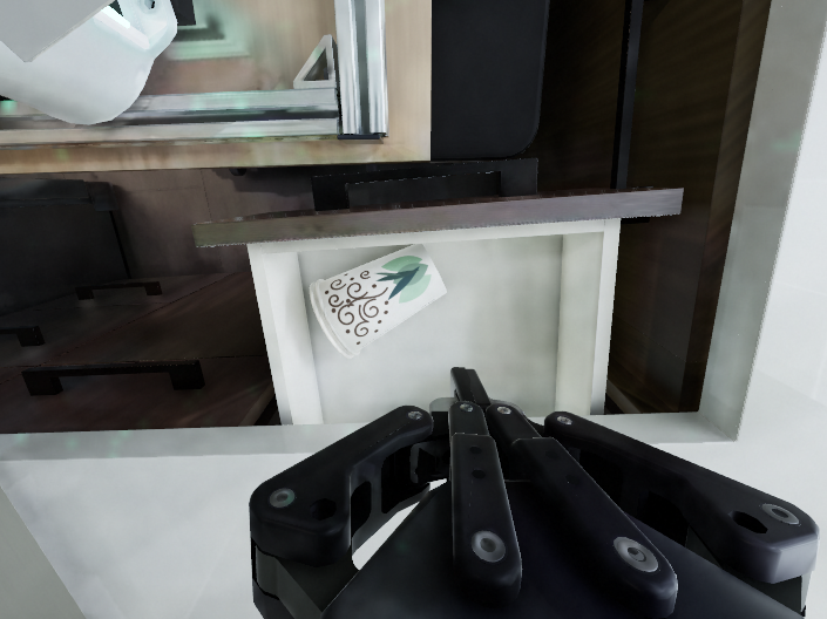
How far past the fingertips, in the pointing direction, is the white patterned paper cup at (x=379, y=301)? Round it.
16 centimetres.

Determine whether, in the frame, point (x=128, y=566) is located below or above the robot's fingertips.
Below.

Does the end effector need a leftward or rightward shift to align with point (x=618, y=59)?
Right.

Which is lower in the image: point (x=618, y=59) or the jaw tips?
The jaw tips.

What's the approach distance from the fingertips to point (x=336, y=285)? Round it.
17 centimetres.

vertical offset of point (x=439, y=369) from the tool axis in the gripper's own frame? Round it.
Down 9 centimetres.

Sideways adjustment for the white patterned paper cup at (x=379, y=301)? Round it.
Left 5 centimetres.

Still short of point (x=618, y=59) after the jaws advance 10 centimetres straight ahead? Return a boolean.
True

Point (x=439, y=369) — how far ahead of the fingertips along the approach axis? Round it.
25 centimetres.

